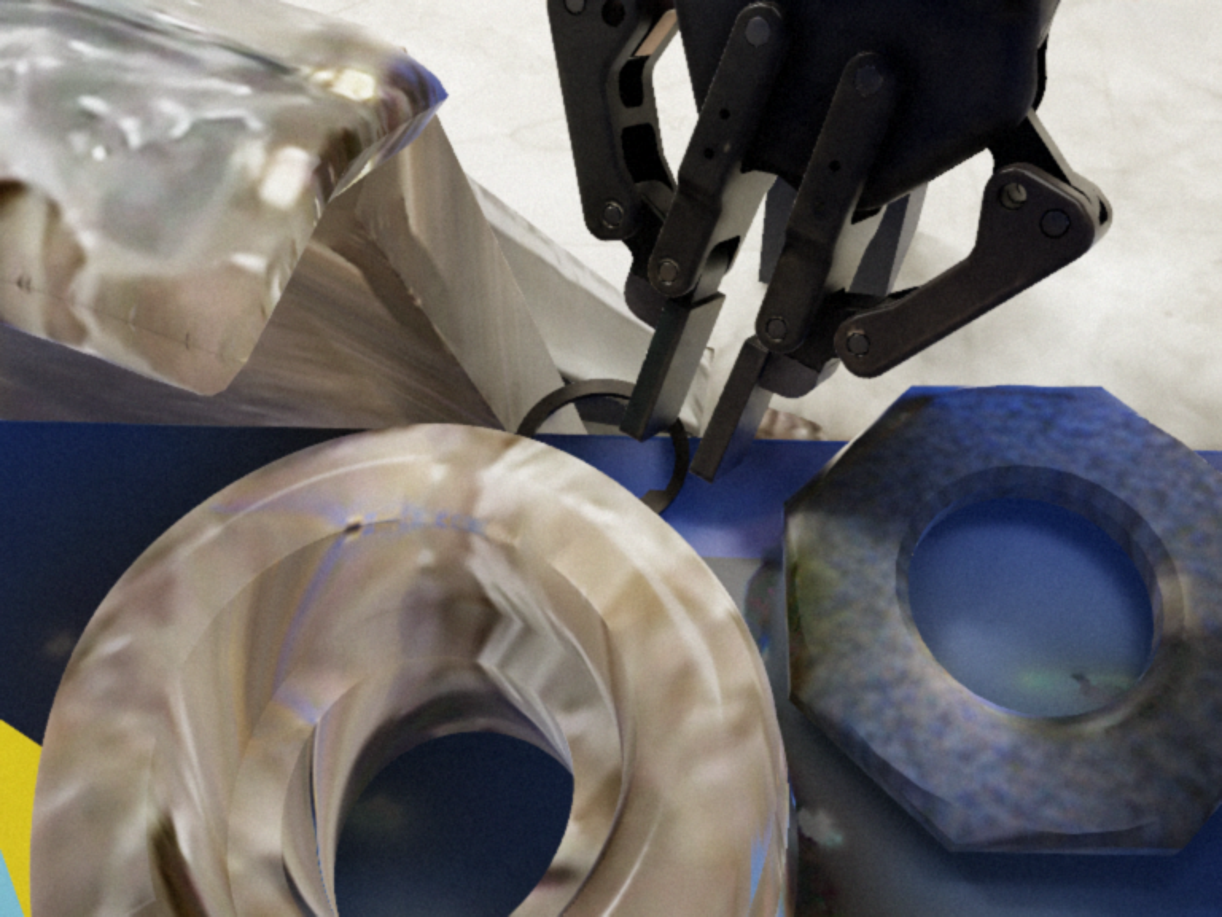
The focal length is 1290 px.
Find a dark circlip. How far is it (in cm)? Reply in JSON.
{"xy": [610, 386], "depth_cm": 34.2}
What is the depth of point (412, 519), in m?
0.232
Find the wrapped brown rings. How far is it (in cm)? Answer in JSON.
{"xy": [524, 543], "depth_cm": 22.9}
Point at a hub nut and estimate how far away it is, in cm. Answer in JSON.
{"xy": [1122, 473], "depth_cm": 30.9}
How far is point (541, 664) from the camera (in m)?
0.252
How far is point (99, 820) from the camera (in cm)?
20.7
